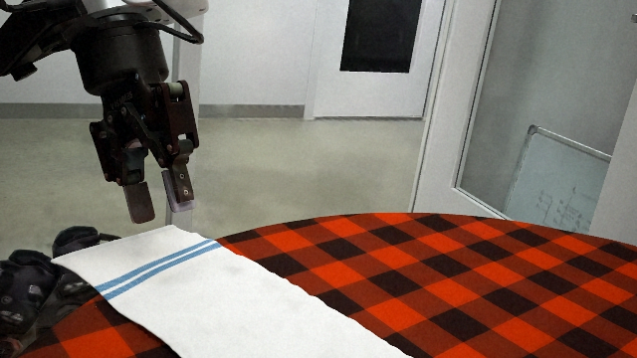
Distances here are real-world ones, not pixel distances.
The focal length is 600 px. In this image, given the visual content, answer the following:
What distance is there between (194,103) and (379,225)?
118.5 centimetres

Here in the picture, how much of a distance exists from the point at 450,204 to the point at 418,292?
1.58 meters

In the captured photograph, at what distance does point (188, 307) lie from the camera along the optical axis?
0.51m

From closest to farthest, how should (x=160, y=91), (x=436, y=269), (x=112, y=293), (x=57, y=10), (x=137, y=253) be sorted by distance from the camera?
(x=57, y=10) → (x=160, y=91) → (x=112, y=293) → (x=137, y=253) → (x=436, y=269)

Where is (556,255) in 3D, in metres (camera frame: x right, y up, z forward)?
(0.283, -0.090, 0.715)

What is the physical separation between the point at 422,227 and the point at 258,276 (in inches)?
10.09

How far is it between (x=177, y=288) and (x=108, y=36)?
0.22 metres

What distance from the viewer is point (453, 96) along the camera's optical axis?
2080 millimetres

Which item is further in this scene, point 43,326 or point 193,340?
point 43,326

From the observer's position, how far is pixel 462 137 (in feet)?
6.76

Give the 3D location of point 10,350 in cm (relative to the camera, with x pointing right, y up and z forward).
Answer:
(-76.6, -42.7, 149.7)

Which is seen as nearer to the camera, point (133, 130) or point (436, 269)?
point (133, 130)

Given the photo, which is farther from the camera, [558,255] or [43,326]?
[43,326]

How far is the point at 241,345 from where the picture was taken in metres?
0.47

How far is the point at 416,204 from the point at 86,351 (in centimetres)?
193.6

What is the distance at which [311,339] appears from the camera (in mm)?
492

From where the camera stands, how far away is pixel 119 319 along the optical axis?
19.22 inches

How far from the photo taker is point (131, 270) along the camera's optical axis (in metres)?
0.55

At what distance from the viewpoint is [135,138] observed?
0.53 meters

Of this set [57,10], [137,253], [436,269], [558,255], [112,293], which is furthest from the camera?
[558,255]

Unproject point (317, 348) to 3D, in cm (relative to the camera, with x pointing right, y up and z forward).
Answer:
(-0.1, -13.6, 48.3)

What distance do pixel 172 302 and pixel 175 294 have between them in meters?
0.01

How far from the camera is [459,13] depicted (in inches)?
79.96
